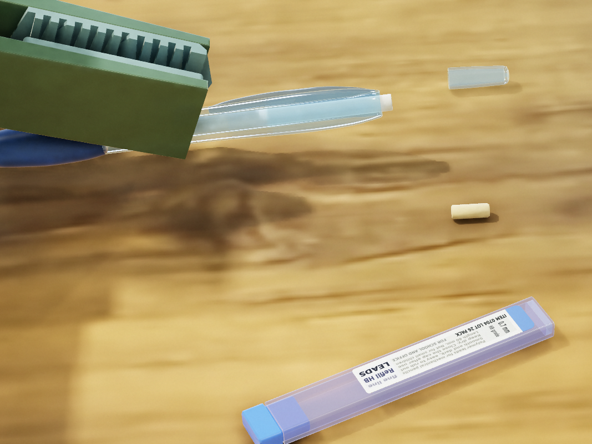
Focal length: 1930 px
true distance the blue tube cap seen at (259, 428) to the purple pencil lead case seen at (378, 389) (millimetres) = 29
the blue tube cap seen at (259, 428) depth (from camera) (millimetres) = 433
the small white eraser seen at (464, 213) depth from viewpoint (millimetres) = 485
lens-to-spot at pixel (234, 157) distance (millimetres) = 510
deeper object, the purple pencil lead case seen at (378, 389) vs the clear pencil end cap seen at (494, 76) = clear pencil end cap
